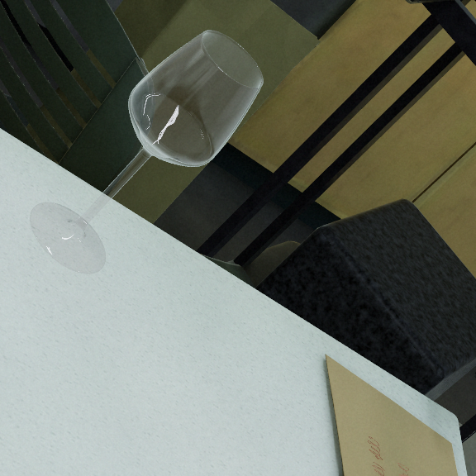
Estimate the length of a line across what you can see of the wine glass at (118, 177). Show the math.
True size ≈ 23.5 cm
Opposite edges: (45, 251), (246, 50)
Apparent size = √((246 − 45)² + (251 − 50)²) = 284 px
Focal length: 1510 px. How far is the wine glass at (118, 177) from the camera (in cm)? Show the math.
Depth = focal length × true size ÷ apparent size = 1510 × 23.5 ÷ 284 = 124.9 cm
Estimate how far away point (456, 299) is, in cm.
275.9
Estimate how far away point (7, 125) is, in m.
1.458
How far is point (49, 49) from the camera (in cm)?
141.9
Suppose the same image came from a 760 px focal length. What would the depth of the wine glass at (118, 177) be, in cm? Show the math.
Depth = focal length × true size ÷ apparent size = 760 × 23.5 ÷ 284 = 62.9 cm
